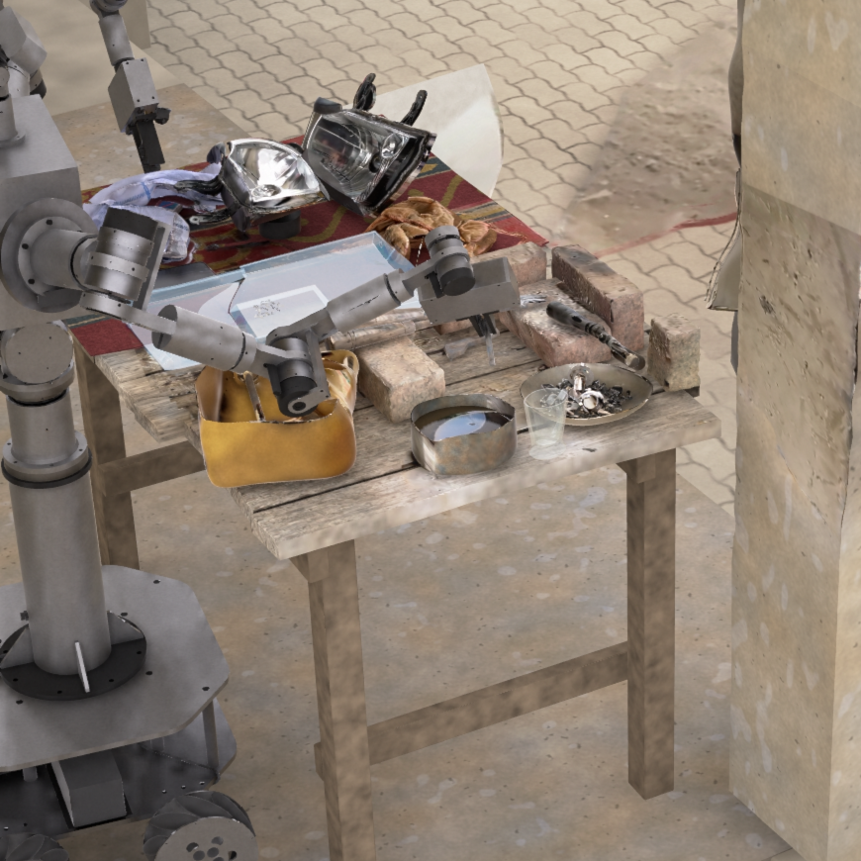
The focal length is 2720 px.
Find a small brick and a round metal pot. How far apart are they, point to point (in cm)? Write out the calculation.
Small brick: at (676, 335), depth ≈ 429.8 cm
Round metal pot: at (470, 449), depth ≈ 413.1 cm
Gap across the image ≈ 37.1 cm
Depth gap = 429.8 - 413.1 = 16.7 cm
Straight-line distance = sqrt(gap across the image^2 + depth gap^2) = sqrt(37.1^2 + 16.7^2) = 40.7 cm
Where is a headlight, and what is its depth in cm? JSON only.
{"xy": [259, 170], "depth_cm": 490.1}
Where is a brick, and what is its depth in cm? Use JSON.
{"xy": [619, 298], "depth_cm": 441.3}
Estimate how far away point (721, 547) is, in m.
5.40
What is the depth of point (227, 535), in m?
5.49
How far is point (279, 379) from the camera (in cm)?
395.2
